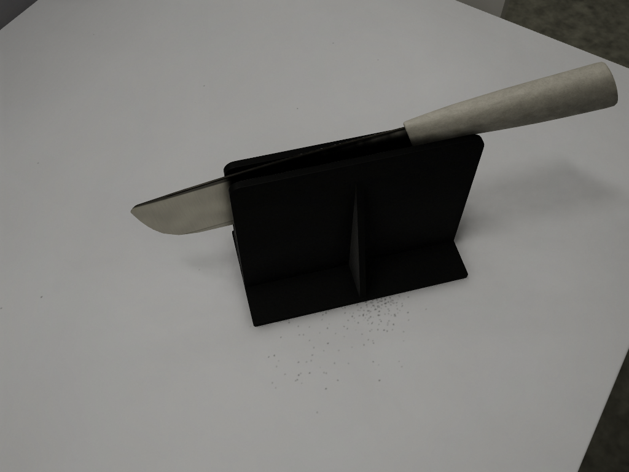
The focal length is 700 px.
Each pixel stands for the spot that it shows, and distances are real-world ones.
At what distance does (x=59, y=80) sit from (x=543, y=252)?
0.430 meters

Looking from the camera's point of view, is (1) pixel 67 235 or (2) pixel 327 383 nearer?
(2) pixel 327 383

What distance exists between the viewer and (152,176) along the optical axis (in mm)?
559

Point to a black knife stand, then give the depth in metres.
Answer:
(400, 237), 0.497 metres

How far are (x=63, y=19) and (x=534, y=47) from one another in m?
0.436

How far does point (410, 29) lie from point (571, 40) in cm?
123.0

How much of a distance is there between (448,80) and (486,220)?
0.149m

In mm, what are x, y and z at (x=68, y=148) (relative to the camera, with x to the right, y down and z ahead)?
(-201, -71, 574)

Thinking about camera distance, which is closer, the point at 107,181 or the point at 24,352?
the point at 24,352

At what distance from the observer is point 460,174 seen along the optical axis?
0.449 meters

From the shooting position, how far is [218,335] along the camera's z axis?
485 mm

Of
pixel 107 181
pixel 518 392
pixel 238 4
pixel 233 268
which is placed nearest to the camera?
pixel 518 392

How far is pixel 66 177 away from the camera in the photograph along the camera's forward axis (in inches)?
21.95

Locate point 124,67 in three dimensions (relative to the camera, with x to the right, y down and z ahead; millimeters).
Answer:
(-169, -149, 623)

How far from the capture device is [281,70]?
62.2 cm

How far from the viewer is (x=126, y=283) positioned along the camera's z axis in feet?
1.663

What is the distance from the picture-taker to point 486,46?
639 millimetres

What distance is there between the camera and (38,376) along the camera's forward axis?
0.469 metres
